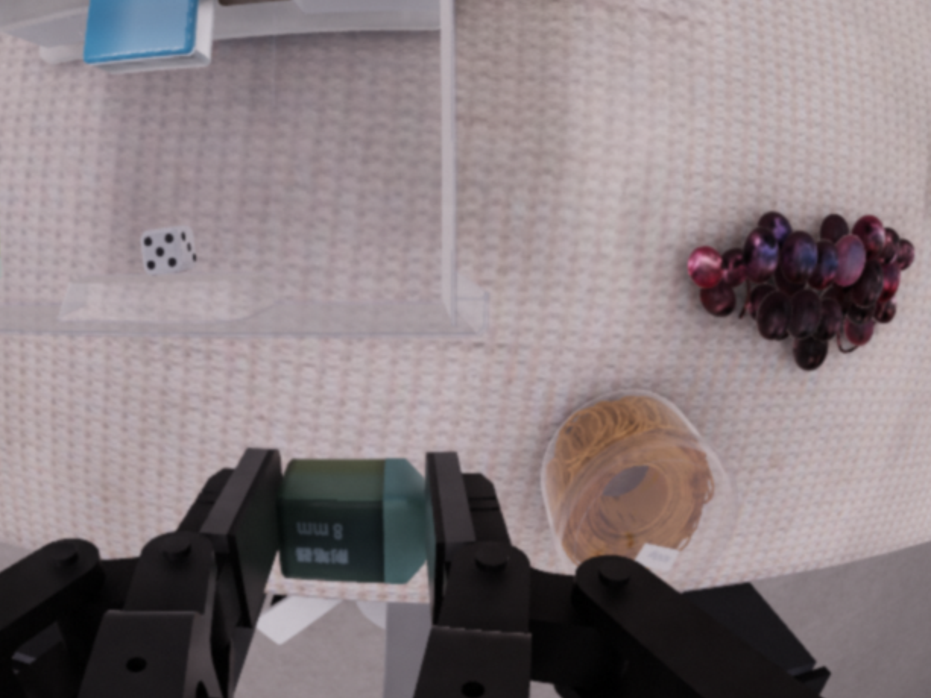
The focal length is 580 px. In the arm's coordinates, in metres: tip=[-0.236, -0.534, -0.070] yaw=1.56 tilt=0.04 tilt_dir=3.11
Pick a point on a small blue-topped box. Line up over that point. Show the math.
Small blue-topped box: pixel (132, 5)
Where the gripper would land: (357, 463)
Offset right in the picture ≈ -0.076 m
Offset up in the picture ≈ 0.132 m
Picture right, in the arm's axes = (cos(yaw), sin(yaw)) = (cos(1.56), sin(1.56)) = (0.011, 1.000)
Picture up, in the arm's axes = (-sin(yaw), cos(yaw)) = (-1.000, 0.011)
Move = offset right · picture right + offset up · picture up = -0.076 · (0.011, 1.000) + 0.132 · (-1.000, 0.011) = (-0.133, -0.075) m
New position = tip + move = (-0.236, -0.534) + (-0.133, -0.075) = (-0.369, -0.609) m
Length of the move = √((-0.133)² + (-0.075)²) = 0.153 m
Lined up already (within 0.02 m)? 0.153 ≥ 0.02, so no
